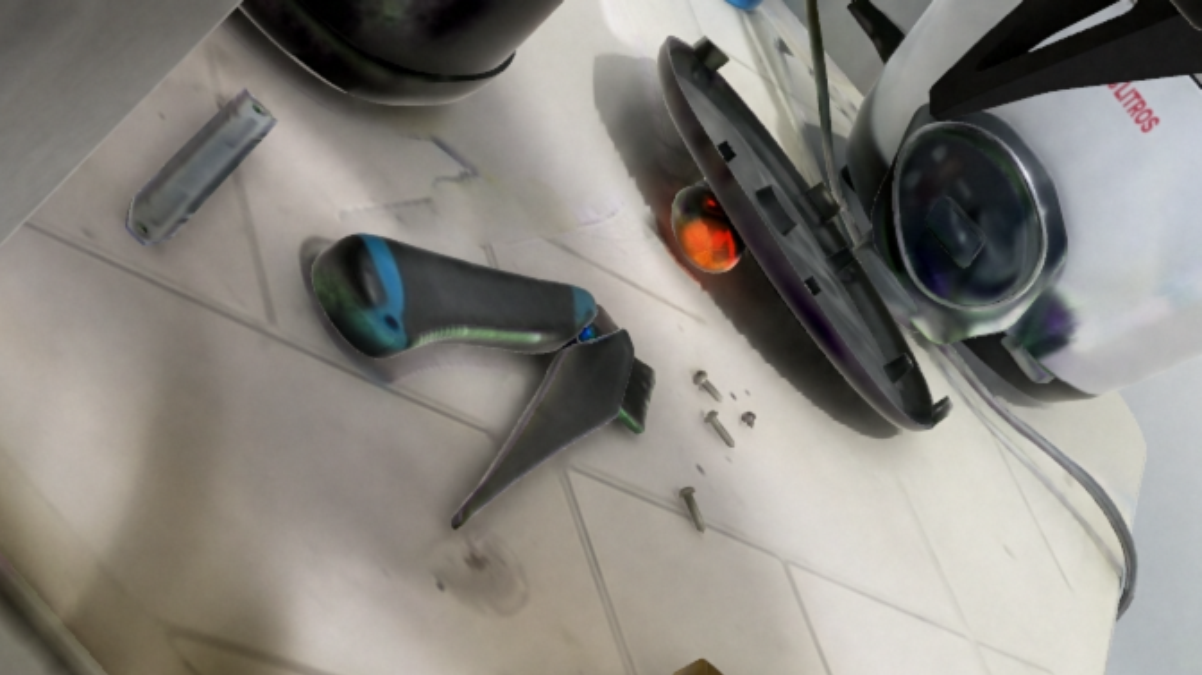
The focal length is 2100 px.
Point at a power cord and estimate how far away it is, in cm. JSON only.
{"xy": [1124, 534], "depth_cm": 98.5}
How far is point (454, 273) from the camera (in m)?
0.660
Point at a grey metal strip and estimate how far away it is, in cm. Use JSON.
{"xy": [219, 158], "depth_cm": 62.1}
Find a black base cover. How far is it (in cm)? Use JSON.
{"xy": [807, 242], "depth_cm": 94.0}
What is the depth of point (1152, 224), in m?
0.916
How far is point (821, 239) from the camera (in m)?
0.971
